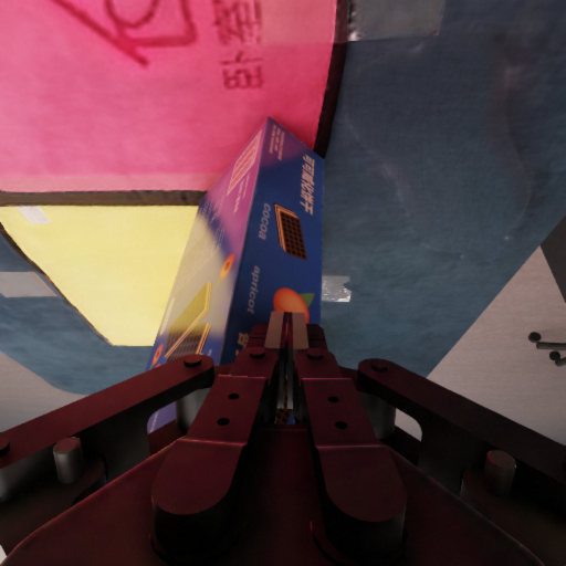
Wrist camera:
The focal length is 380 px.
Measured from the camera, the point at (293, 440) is 8 cm away.
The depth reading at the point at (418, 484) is 7 cm.
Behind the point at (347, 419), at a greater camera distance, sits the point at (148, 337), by 48 cm.
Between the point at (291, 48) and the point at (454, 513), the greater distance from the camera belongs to the point at (291, 48).
